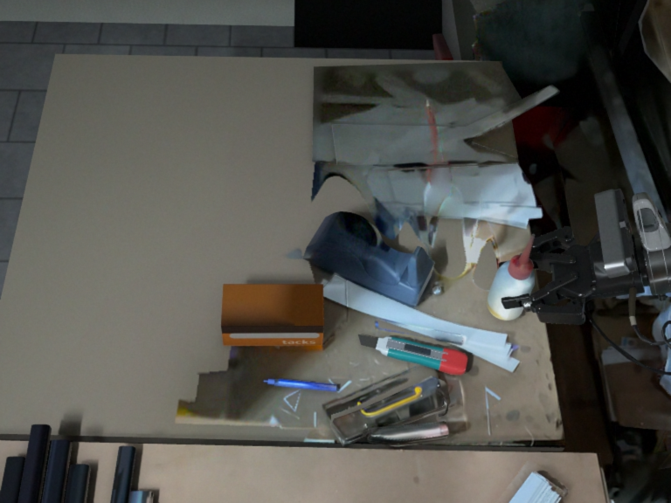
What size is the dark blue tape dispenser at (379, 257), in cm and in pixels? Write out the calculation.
Physical size ≈ 17.5 cm
Edges: (316, 230), (429, 279)
Apparent size = √((429 - 316)² + (279 - 230)²) = 123 px
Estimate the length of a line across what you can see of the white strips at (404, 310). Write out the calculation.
Physical size ≈ 27.4 cm
Edges: (330, 281), (511, 354)
Apparent size = √((511 - 330)² + (354 - 281)²) = 195 px
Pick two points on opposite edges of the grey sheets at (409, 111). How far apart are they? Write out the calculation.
Physical size ≈ 31.7 cm
Edges: (312, 115), (501, 109)
Apparent size = √((501 - 312)² + (115 - 109)²) = 189 px
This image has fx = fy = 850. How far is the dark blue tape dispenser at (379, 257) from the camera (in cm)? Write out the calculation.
Distance from the camera = focal length × physical size / apparent size = 850 × 17.5 / 123 = 120.9 cm
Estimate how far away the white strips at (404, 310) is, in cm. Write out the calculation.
Distance from the camera = focal length × physical size / apparent size = 850 × 27.4 / 195 = 119.4 cm
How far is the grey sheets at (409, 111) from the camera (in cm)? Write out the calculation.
Distance from the camera = focal length × physical size / apparent size = 850 × 31.7 / 189 = 142.6 cm
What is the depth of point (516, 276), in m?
1.111
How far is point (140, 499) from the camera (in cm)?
97.2
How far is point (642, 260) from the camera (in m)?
1.063
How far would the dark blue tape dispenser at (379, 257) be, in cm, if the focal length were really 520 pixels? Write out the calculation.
Distance from the camera = focal length × physical size / apparent size = 520 × 17.5 / 123 = 74.0 cm
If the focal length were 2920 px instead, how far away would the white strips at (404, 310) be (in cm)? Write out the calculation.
Distance from the camera = focal length × physical size / apparent size = 2920 × 27.4 / 195 = 410.3 cm
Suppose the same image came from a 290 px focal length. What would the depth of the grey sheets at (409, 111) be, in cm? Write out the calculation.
Distance from the camera = focal length × physical size / apparent size = 290 × 31.7 / 189 = 48.6 cm
